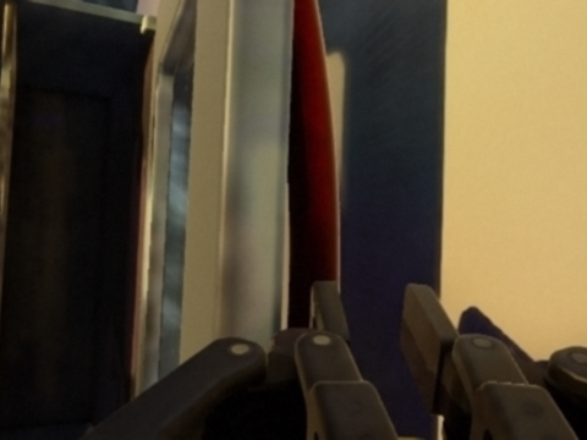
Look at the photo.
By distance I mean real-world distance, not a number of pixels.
Distance, the point at 454,439 to the point at 291,274? 3.2 inches.
depth from camera for the point at 69,197 22.7 inches.
Is the point at 77,384 less than 40 inches away from where the picture was taken? Answer yes or no. Yes.
What depth does the camera see the point at 209,55 at? 7.2 inches.
Please report the distance between the lens and the point at 454,439. 5.1 inches.
